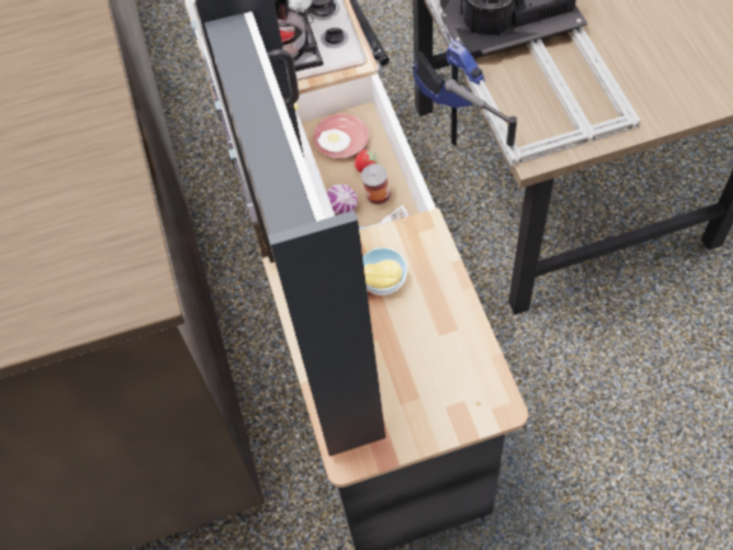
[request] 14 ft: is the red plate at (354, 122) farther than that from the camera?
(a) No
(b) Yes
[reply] a
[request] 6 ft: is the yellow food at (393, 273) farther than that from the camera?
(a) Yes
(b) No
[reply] b
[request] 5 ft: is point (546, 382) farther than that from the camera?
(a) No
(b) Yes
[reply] b
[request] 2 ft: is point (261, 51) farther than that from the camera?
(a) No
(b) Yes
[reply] b
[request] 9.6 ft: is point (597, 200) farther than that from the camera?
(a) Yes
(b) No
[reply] b
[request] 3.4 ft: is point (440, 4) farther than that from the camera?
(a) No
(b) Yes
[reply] b
